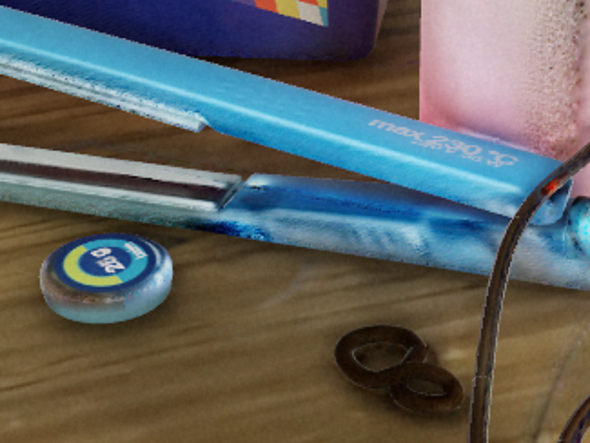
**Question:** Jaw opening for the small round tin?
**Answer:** 4.4 cm

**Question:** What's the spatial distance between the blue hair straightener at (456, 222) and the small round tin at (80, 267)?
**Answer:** 12.8 cm

